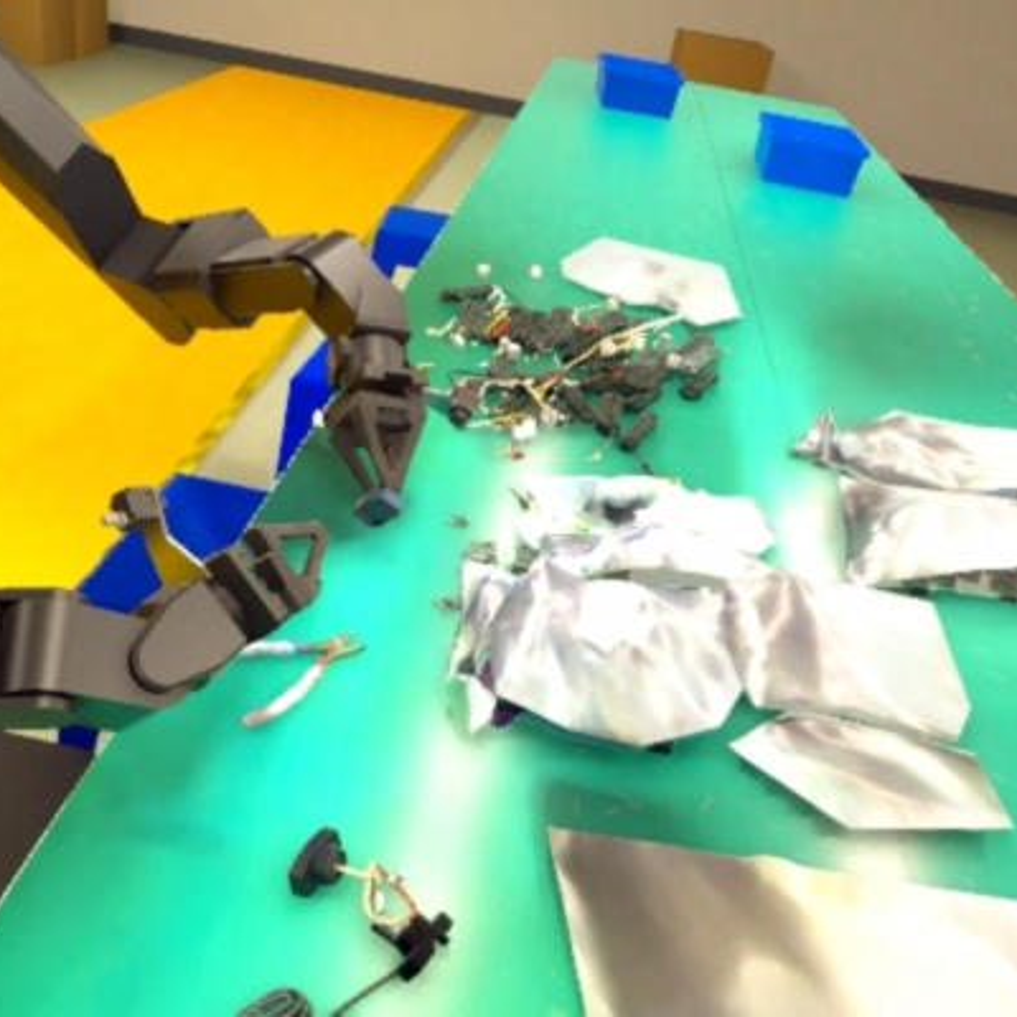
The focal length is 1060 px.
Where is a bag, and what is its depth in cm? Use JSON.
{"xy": [809, 756], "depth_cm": 92.8}
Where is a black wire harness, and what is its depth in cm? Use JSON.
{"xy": [375, 896], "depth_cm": 73.8}
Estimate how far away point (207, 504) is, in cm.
170.9
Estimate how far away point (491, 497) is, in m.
1.282
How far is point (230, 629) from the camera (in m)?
0.705
